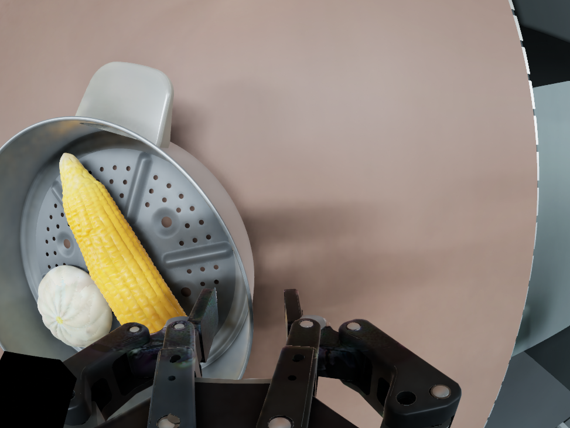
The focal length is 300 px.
| gripper approach offset of point (202, 30) | 8.6 cm |
| the yellow corn seen at (113, 264) lateral position vs fingertips | left: 10.0 cm |
| point (202, 30) left-right relation to gripper | left |
